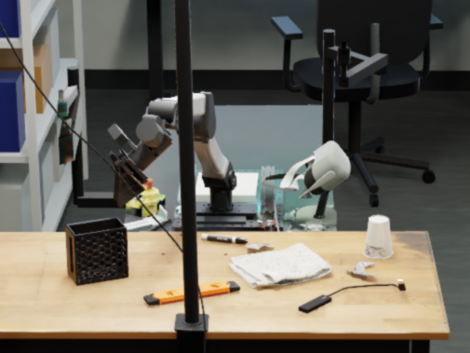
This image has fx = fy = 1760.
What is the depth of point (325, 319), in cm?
408.6
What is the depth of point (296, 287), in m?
4.26
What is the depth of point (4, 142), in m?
6.21
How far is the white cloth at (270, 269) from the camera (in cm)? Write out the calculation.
Physical size ≈ 21.7 cm
Edges: (238, 276), (321, 258)
Apparent size = √((321 − 238)² + (276 − 258)²) = 85 px
Distance = focal length × physical size ÷ apparent size = 1760 × 21.7 ÷ 85 = 449.3 cm
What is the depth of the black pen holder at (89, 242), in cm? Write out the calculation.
Physical size ≈ 15.2 cm
Edges: (92, 220), (102, 282)
Apparent size = √((102 − 92)² + (282 − 220)²) = 63 px
Distance = focal length × physical size ÷ apparent size = 1760 × 15.2 ÷ 63 = 424.6 cm
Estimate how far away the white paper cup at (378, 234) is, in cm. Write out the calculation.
Physical size ≈ 11.2 cm
Edges: (378, 215), (378, 259)
Apparent size = 259 − 215 = 44 px
Distance = focal length × physical size ÷ apparent size = 1760 × 11.2 ÷ 44 = 448.0 cm
